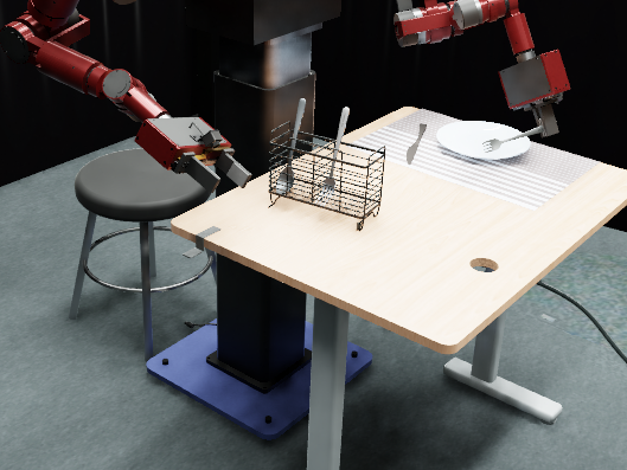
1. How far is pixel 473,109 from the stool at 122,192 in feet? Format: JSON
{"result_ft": 4.7}
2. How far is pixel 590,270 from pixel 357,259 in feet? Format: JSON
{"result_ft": 4.9}
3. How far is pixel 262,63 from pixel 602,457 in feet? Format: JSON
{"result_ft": 3.8}
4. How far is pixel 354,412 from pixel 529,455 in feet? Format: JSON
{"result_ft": 1.3}
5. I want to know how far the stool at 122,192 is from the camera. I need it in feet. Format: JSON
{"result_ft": 7.6}
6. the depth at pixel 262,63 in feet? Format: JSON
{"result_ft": 6.4}
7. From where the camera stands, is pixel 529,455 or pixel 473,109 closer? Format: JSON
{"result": "pixel 529,455"}
